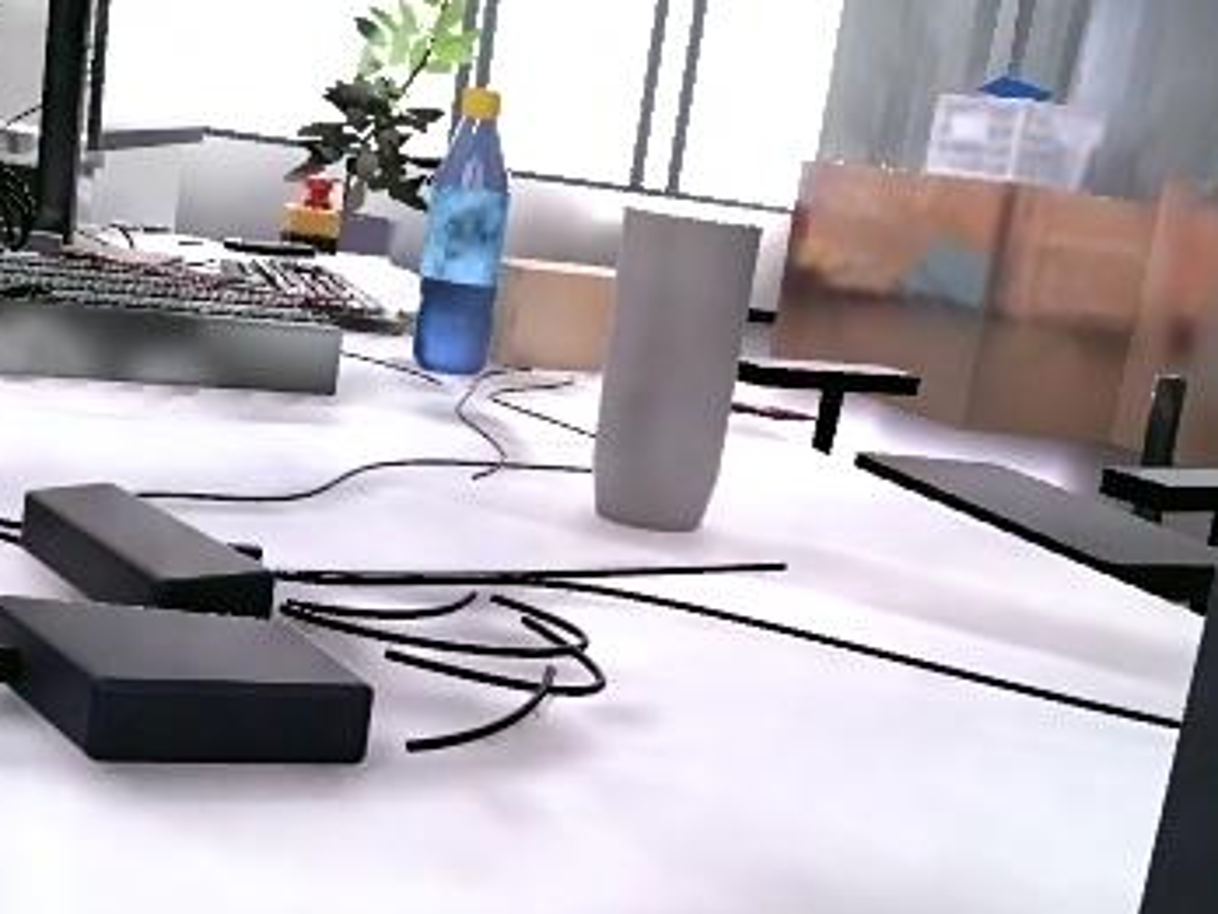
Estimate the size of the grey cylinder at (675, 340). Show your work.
Real size ≈ 17.0 cm
Opposite edges: (649, 528), (694, 213)
Apparent size = √((694 − 649)² + (528 − 213)²) = 318 px
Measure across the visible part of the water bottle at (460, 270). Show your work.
Real size ≈ 23.6 cm
Opposite edges: (448, 374), (483, 87)
Apparent size = √((483 − 448)² + (374 − 87)²) = 289 px
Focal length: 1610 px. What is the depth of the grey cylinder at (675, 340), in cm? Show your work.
Depth = focal length × real size / apparent size = 1610 × 17.0 / 318 = 86.1 cm
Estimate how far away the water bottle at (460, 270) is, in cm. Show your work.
Depth = focal length × real size / apparent size = 1610 × 23.6 / 289 = 131.5 cm
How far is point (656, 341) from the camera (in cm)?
85.0
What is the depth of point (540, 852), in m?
0.455
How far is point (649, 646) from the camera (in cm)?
66.6
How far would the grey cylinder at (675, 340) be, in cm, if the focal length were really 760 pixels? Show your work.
Depth = focal length × real size / apparent size = 760 × 17.0 / 318 = 40.6 cm
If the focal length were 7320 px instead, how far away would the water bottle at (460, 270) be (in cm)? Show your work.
Depth = focal length × real size / apparent size = 7320 × 23.6 / 289 = 597.8 cm
